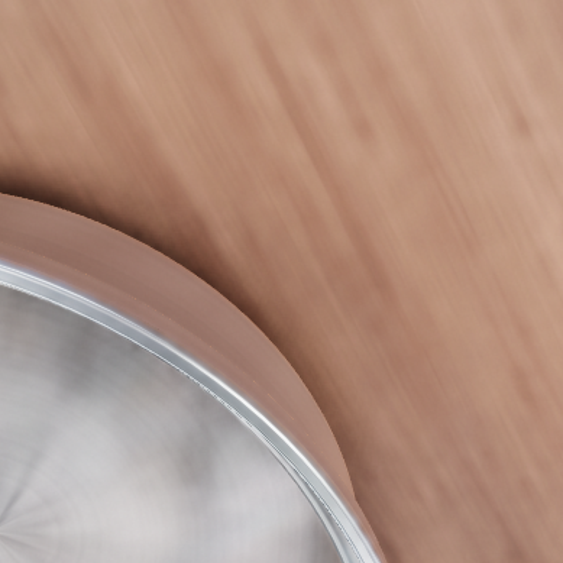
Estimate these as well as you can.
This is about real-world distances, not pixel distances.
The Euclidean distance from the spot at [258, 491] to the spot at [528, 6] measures 6.1 cm.
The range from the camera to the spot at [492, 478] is 11.8 cm.
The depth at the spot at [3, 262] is 7.6 cm.
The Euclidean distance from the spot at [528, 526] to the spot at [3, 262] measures 7.3 cm.
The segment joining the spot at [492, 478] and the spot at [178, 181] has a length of 5.0 cm.
